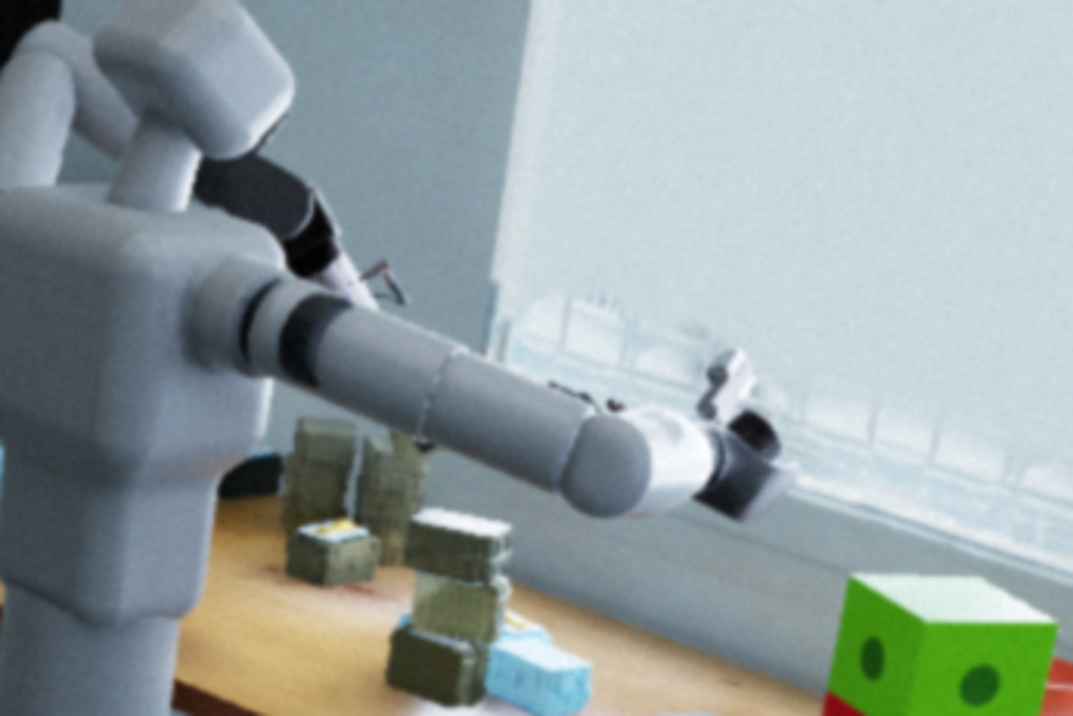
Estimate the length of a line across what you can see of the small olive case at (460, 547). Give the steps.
Actual span ≈ 10.4 cm
Edges: (406, 536), (508, 558)
Apparent span = √((508 − 406)² + (558 − 536)²) = 104 px
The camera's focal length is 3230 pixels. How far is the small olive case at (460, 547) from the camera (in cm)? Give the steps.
Distance = focal length × actual span / apparent span = 3230 × 10.4 / 104 = 323.0 cm
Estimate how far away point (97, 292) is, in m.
2.85
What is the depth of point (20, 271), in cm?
293.4
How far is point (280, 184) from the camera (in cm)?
320.2
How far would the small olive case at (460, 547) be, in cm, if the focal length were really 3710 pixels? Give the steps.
Distance = focal length × actual span / apparent span = 3710 × 10.4 / 104 = 371.0 cm
